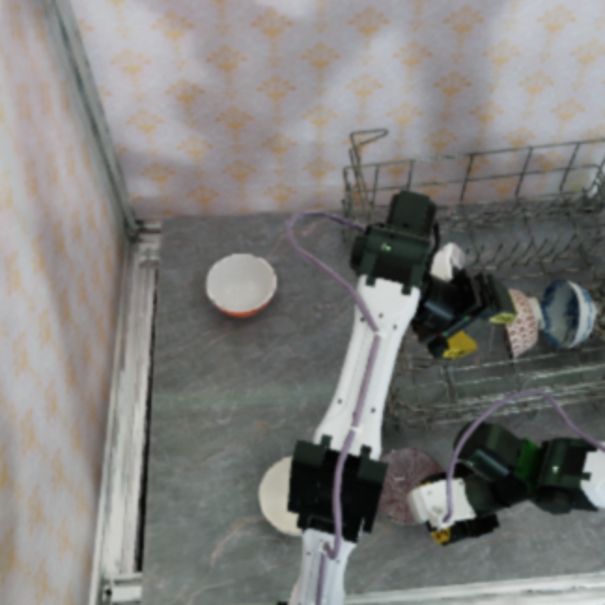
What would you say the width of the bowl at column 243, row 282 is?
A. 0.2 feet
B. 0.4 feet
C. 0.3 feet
B.

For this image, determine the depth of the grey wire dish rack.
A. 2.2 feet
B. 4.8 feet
B.

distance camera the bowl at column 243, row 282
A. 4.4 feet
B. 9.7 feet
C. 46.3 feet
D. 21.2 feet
A.

